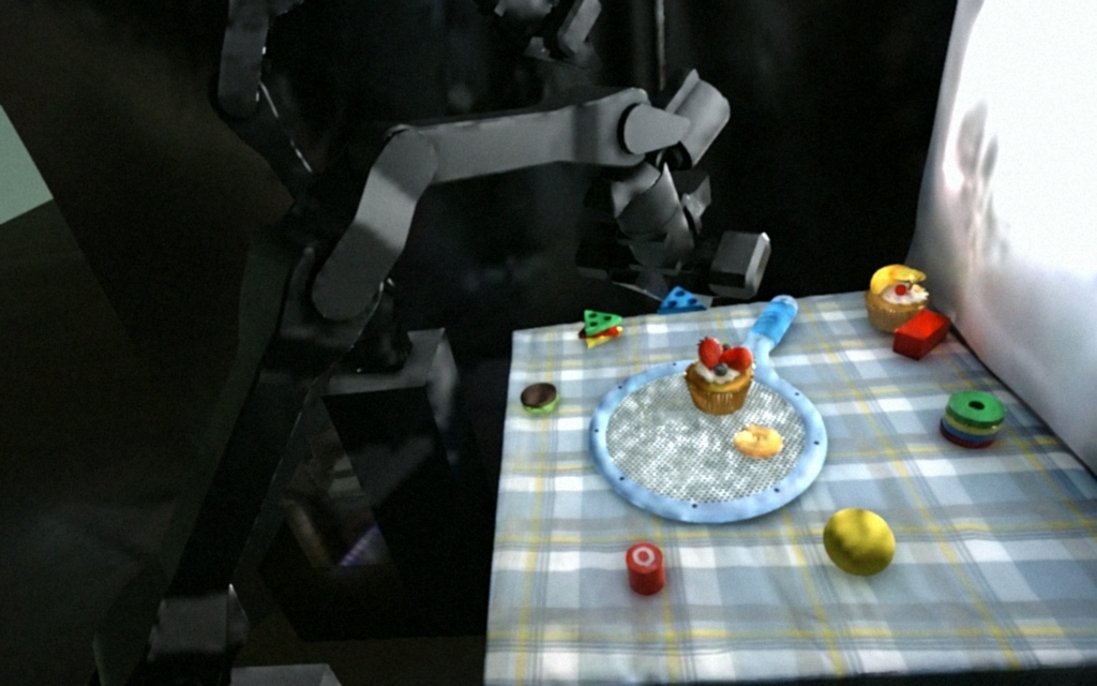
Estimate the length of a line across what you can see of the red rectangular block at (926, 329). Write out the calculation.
True span ≈ 6.6 cm
Edges: (897, 353), (943, 316)
Span in pixels = sqrt((943 - 897)^2 + (353 - 316)^2) = 59 px
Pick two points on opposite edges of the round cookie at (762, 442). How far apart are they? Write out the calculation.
True span ≈ 4.5 cm
Edges: (734, 437), (783, 446)
Span in pixels = sqrt((783 - 734)^2 + (446 - 437)^2) = 50 px
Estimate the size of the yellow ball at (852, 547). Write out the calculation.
True span ≈ 4.9 cm
Edges: (835, 565), (881, 519)
Span in pixels = sqrt((881 - 835)^2 + (565 - 519)^2) = 65 px
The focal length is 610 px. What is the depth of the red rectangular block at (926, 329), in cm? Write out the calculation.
Depth = focal length * true span / span in pixels = 610 * 6.6 / 59 = 68.2 cm
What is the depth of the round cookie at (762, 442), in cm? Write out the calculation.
Depth = focal length * true span / span in pixels = 610 * 4.5 / 50 = 54.9 cm
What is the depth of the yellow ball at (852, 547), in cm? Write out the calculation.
Depth = focal length * true span / span in pixels = 610 * 4.9 / 65 = 46.0 cm
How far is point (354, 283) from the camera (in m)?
0.34
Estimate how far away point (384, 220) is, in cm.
34.9
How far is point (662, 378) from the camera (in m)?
0.70
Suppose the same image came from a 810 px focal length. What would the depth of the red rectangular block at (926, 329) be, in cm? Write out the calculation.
Depth = focal length * true span / span in pixels = 810 * 6.6 / 59 = 90.6 cm
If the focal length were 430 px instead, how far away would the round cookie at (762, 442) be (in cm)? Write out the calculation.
Depth = focal length * true span / span in pixels = 430 * 4.5 / 50 = 38.7 cm
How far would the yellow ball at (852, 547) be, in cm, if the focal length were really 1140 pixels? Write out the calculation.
Depth = focal length * true span / span in pixels = 1140 * 4.9 / 65 = 85.9 cm
